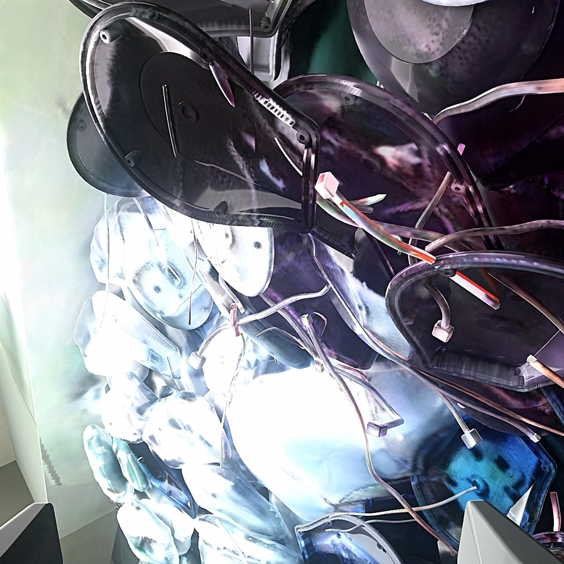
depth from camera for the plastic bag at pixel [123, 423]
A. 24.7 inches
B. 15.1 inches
A

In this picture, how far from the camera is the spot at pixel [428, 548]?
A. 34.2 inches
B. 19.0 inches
B

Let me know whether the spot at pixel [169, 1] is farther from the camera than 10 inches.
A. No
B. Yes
B

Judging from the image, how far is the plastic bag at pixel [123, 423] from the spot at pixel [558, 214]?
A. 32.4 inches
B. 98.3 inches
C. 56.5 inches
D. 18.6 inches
D

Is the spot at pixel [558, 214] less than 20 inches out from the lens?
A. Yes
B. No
A

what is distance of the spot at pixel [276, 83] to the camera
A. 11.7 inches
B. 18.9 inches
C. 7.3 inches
B

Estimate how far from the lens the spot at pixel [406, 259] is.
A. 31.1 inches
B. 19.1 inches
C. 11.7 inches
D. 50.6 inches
C

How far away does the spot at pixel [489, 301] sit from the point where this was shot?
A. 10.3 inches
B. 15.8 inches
A

